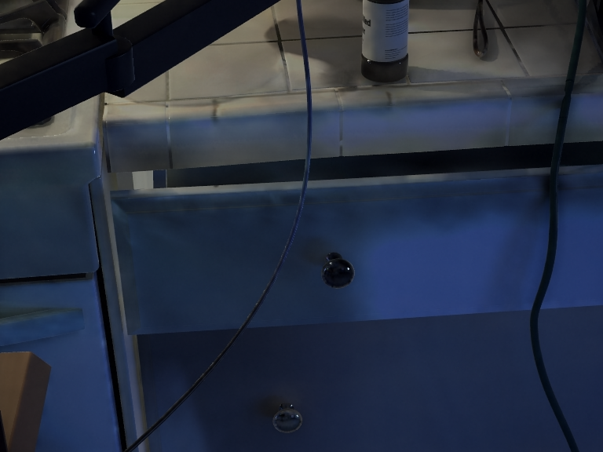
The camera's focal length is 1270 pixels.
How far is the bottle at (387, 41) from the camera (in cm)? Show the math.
Real span: about 4.1 cm
Opposite edges: (362, 41), (407, 41)
Span in the image = 407 - 362 = 45 px
Depth = focal length * real span / span in the image = 1270 * 4.1 / 45 = 115.7 cm
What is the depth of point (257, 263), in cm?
116.2
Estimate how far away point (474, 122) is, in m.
1.163
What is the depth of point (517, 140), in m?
1.179
